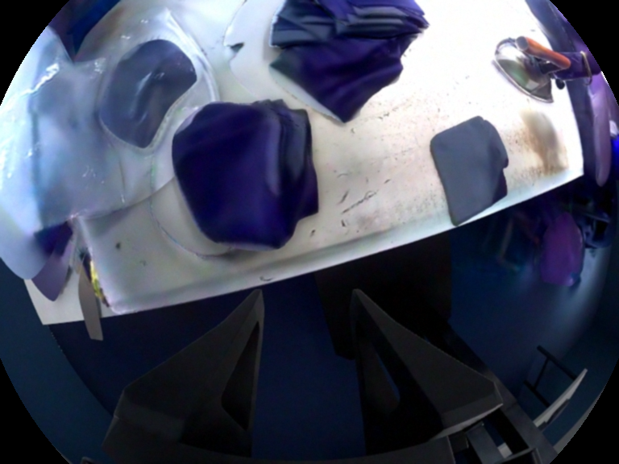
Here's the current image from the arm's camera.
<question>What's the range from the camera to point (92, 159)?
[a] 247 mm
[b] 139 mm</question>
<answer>a</answer>
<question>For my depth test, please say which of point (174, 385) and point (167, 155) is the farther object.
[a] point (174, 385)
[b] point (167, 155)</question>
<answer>b</answer>
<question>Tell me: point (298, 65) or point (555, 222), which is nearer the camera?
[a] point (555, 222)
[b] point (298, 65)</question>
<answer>b</answer>
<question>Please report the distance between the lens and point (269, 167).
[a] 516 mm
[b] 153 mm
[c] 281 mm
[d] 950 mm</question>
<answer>c</answer>
